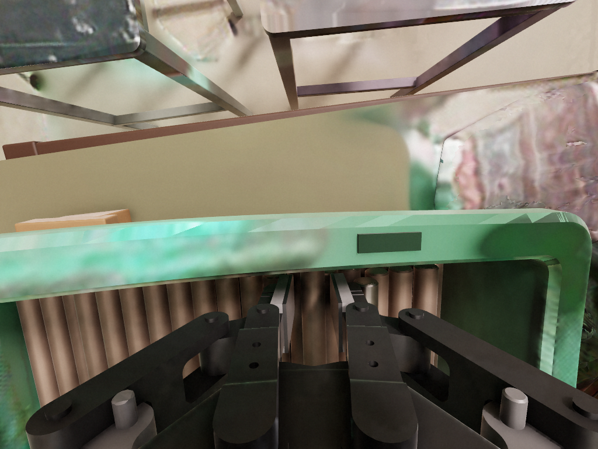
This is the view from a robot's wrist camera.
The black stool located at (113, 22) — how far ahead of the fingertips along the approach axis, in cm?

18.3 cm more.

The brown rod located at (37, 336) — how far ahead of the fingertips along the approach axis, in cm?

1.2 cm more.

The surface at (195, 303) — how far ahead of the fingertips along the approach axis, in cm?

0.7 cm more.

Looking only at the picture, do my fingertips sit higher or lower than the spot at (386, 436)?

The fingertips are higher in the picture.

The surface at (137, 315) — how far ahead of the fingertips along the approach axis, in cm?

0.8 cm more.

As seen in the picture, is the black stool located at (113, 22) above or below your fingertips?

In the picture, the black stool located at (113, 22) is above the fingertips.

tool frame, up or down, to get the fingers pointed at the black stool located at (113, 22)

Move up.

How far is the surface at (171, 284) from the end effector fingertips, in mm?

roughly 75 mm

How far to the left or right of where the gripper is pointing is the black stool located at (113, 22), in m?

Just about 0.196 m left.

